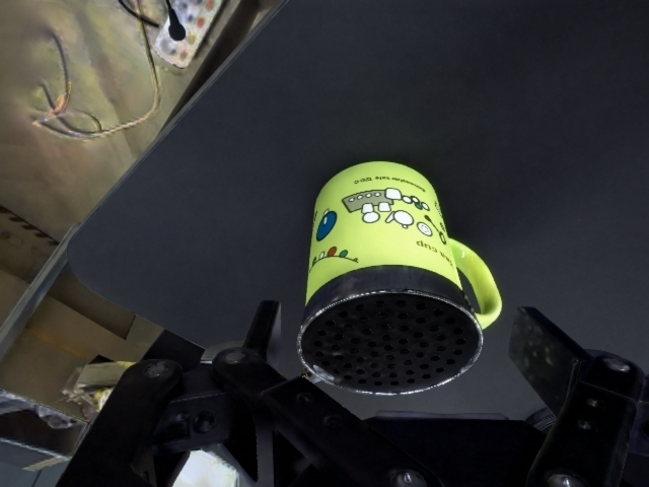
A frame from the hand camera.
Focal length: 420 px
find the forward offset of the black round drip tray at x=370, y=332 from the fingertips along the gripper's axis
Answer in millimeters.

It's 26 mm.

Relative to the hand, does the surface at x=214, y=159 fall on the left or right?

Left, that's it.

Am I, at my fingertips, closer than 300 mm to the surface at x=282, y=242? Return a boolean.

True

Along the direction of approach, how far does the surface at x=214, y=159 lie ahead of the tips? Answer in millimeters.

Close to 115 mm.

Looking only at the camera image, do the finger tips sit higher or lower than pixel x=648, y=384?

In the camera image, the finger tips appear higher than pixel x=648, y=384.

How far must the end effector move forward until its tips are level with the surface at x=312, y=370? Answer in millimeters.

39 mm more.

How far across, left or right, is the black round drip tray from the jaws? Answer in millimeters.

Looks like 5 mm left.

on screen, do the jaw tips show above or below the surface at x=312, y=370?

In the picture, the jaw tips are above the surface at x=312, y=370.

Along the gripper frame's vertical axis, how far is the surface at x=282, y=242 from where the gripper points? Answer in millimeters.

The gripper should go 14 mm down.

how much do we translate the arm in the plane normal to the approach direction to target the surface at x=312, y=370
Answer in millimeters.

Correction is 33 mm left and 52 mm down.

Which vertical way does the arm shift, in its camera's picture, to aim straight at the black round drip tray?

Move down in the image.

